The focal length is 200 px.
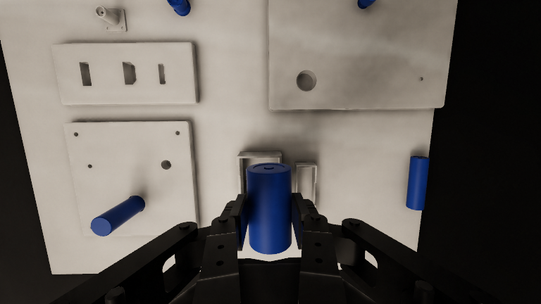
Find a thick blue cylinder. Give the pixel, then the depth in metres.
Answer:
(266, 218), 0.136 metres

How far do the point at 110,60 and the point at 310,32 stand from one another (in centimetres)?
16.7

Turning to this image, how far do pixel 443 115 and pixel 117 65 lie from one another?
299 mm

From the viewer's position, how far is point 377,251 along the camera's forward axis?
8.3cm

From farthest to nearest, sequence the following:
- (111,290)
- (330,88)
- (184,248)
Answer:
(330,88)
(184,248)
(111,290)

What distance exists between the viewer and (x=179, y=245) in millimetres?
91

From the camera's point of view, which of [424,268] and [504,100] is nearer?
[424,268]

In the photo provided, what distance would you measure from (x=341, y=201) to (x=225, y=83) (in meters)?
0.159

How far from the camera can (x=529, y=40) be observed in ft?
0.608

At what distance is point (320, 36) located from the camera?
0.165 meters

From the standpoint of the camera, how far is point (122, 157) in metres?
0.186

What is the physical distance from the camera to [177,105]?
0.186 m

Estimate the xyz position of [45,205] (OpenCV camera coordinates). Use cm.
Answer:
(-22.3, 5.3, 20.2)

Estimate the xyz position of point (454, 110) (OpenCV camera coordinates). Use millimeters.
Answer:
(176, -39, 195)

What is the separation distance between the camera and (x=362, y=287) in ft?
0.302

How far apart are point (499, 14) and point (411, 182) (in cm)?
16.7

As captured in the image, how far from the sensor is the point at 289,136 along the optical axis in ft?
0.630

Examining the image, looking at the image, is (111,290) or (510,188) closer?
(111,290)
